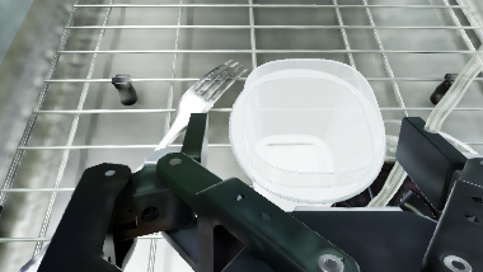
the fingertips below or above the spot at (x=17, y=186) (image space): Above.
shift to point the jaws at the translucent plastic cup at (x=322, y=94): Right by 0.019 metres, up by 0.000 metres.
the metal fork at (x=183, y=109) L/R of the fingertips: Left.
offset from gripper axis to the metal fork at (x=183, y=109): Left by 0.062 metres, down by 0.019 metres.
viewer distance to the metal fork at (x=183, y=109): 0.233 metres.
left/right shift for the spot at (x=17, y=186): Left by 0.163 metres.
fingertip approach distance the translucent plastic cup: 0.034 metres.
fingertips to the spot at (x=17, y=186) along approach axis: 0.037 metres.
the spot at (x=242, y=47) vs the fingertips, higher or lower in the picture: Higher.
